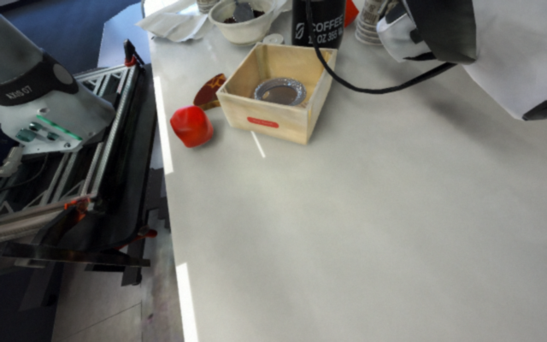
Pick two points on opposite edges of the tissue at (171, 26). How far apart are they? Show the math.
Actual size ≈ 17.6 cm
Edges: (145, 26), (210, 28)
Apparent size = √((210 − 145)² + (28 − 26)²) = 65 px
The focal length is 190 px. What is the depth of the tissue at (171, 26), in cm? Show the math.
Distance from the camera = focal length × actual size ÷ apparent size = 190 × 17.6 ÷ 65 = 51.4 cm
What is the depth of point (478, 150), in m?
0.24
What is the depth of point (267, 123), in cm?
26.8
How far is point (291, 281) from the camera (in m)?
0.19
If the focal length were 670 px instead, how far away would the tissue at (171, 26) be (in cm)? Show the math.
Distance from the camera = focal length × actual size ÷ apparent size = 670 × 17.6 ÷ 65 = 181.4 cm
